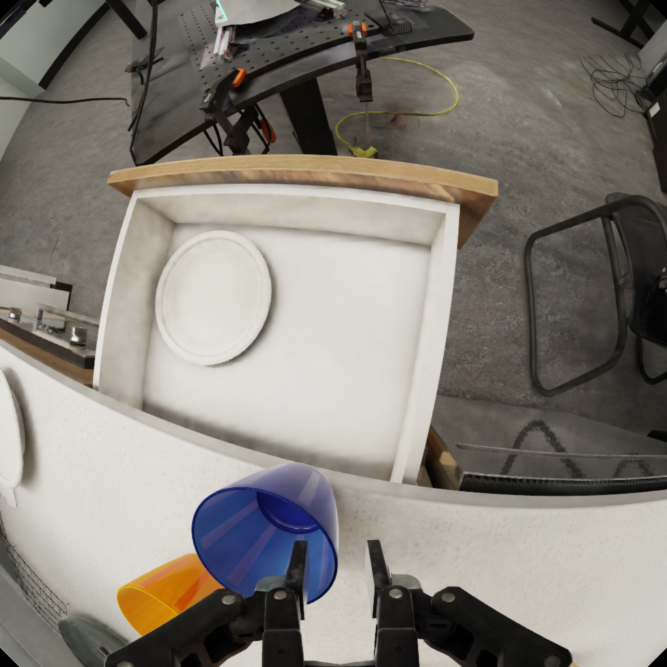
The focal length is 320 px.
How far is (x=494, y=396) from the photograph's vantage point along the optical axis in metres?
0.999

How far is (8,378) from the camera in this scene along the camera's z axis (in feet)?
0.892

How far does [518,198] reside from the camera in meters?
1.023

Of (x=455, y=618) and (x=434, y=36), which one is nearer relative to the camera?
(x=455, y=618)

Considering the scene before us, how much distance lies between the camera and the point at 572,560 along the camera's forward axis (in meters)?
0.166

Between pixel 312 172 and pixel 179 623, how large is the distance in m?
0.315

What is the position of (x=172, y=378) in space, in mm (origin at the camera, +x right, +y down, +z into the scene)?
(-225, 63, 401)

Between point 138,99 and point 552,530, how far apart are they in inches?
33.35

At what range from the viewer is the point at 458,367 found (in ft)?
3.365

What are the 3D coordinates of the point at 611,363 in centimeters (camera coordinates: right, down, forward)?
(70.5, 7.7, 57.8)

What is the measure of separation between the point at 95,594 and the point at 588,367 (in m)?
1.508

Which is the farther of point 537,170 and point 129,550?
point 537,170

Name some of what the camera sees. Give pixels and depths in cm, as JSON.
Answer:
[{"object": "plate", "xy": [200, 278], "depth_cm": 40.1}, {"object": "chair", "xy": [647, 227], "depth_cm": 51.1}]

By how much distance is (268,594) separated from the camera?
0.281 feet

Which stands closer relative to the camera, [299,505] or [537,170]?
[299,505]

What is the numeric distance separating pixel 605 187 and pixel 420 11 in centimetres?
125.8

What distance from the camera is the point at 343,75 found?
3.841 ft

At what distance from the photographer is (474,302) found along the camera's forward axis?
1031 mm
